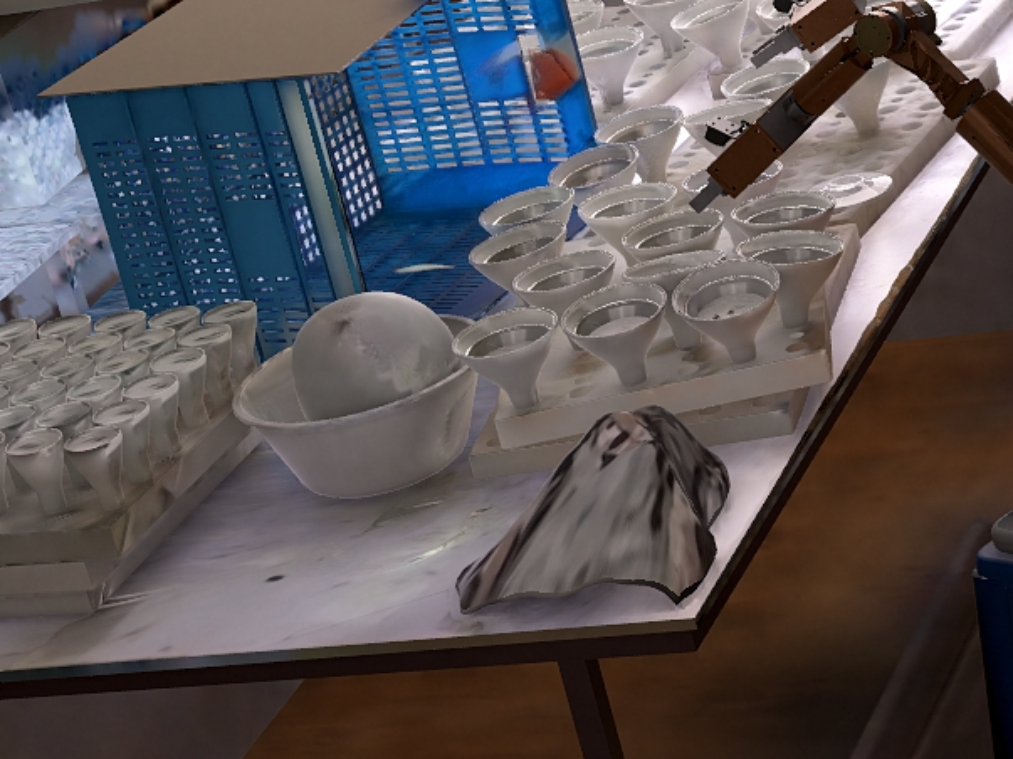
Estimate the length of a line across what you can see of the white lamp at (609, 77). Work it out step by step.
Actual size ≈ 11.6 cm
Edge pixels: (609, 26), (609, 105)
Size in the image = 105 - 26 = 79 px
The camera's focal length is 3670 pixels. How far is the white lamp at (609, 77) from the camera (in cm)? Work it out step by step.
Distance = focal length × actual size / size in the image = 3670 × 11.6 / 79 = 538.9 cm
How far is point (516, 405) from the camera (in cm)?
401.4
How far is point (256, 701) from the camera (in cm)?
536.9
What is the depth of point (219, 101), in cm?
429.0
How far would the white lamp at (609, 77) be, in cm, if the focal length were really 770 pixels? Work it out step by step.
Distance = focal length × actual size / size in the image = 770 × 11.6 / 79 = 113.1 cm
